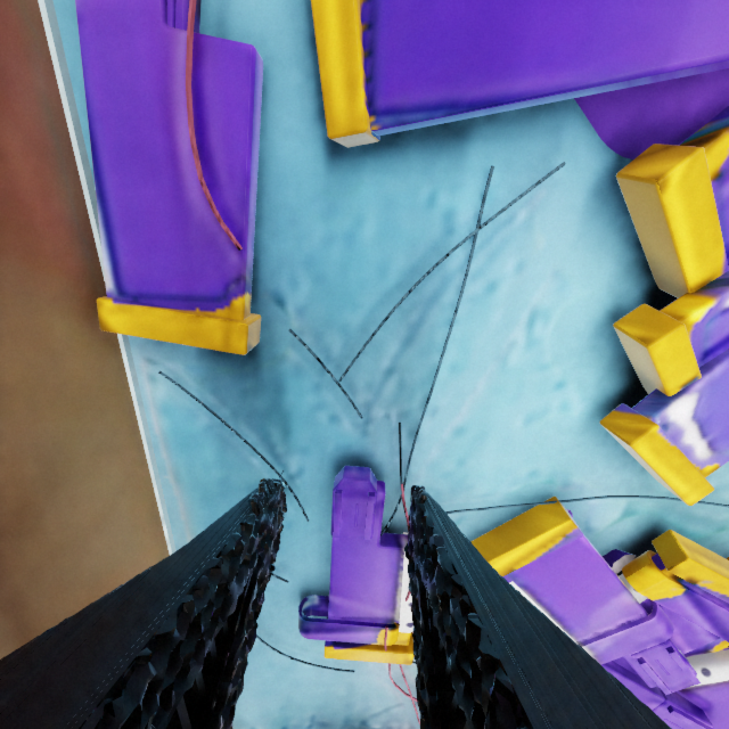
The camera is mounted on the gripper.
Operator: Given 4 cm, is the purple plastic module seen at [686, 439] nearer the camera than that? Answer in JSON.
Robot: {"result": false}
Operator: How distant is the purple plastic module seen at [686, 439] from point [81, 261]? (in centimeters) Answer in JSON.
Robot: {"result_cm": 15.4}
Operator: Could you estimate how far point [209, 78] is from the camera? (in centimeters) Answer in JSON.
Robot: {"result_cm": 6.2}
